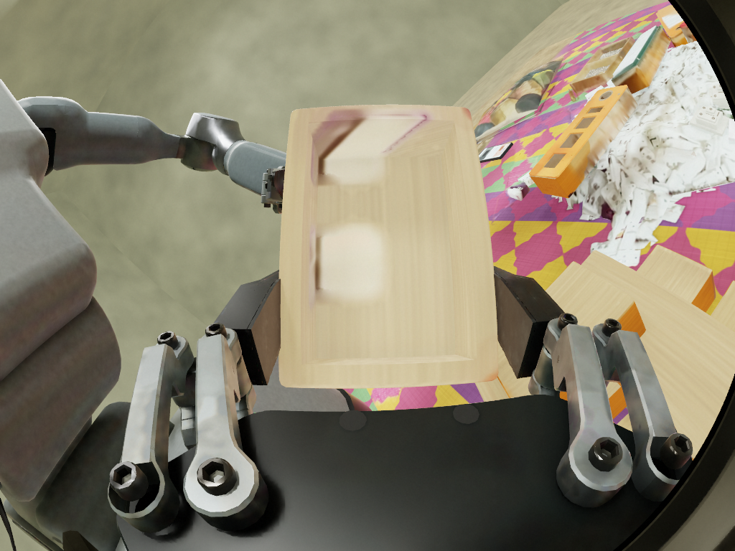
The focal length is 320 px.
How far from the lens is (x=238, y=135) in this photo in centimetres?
51.6

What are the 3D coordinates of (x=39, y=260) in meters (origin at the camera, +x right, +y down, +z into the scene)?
(-0.250, -0.011, 0.157)

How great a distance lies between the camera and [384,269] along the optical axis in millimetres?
141

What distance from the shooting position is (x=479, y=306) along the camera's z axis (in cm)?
10.6

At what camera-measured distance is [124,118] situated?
0.382 m

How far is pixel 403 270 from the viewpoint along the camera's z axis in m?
0.141

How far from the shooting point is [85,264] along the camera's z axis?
20.6 centimetres

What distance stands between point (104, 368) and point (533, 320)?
34.1 centimetres

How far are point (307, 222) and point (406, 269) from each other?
0.156 feet

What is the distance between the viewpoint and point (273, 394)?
0.313 m

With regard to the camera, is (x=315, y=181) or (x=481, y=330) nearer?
(x=481, y=330)

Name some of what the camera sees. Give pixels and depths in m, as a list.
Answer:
- phone (489, 155): 0.895 m
- long orange box (570, 152): 0.388 m
- long green-rimmed box (641, 74): 0.332 m

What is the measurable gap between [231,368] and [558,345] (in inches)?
2.87

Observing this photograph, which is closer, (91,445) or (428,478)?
(428,478)

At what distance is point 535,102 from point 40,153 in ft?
3.696

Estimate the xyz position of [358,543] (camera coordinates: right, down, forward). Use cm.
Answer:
(-0.1, 3.4, 3.1)

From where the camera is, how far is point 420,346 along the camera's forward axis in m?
0.135
